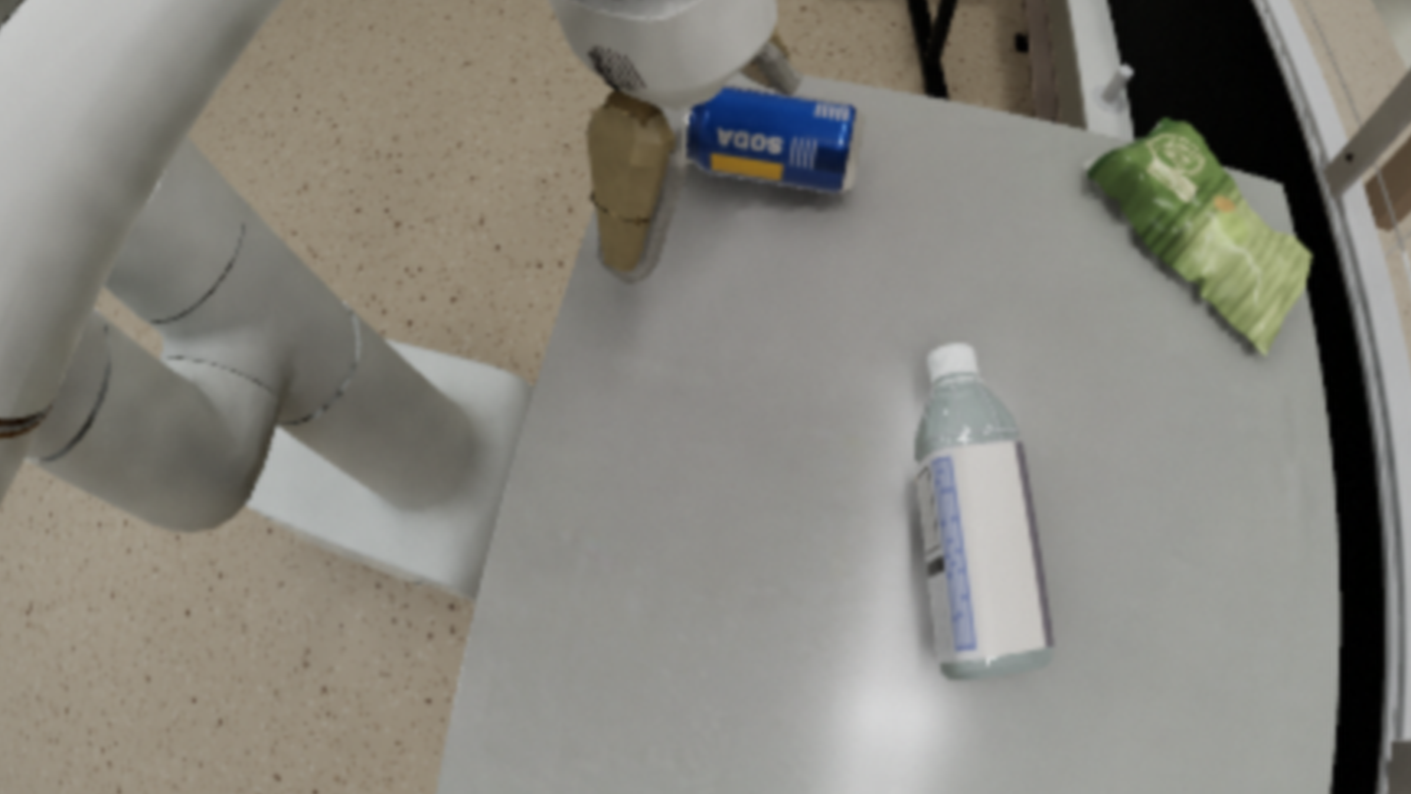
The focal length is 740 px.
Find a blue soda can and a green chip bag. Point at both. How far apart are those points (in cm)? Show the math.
Blue soda can: at (733, 135), depth ≈ 48.6 cm
Green chip bag: at (1193, 207), depth ≈ 50.7 cm
Offset across the image ≈ 35.6 cm
Depth offset = 50.7 - 48.6 = 2.1 cm
Distance = √(offset across the image² + depth offset²) = √(35.6² + 2.1²) = 35.7 cm
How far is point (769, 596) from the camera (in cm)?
40.7
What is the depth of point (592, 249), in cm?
50.7
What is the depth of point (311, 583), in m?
1.169
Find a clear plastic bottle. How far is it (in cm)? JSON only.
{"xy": [978, 566], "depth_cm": 36.2}
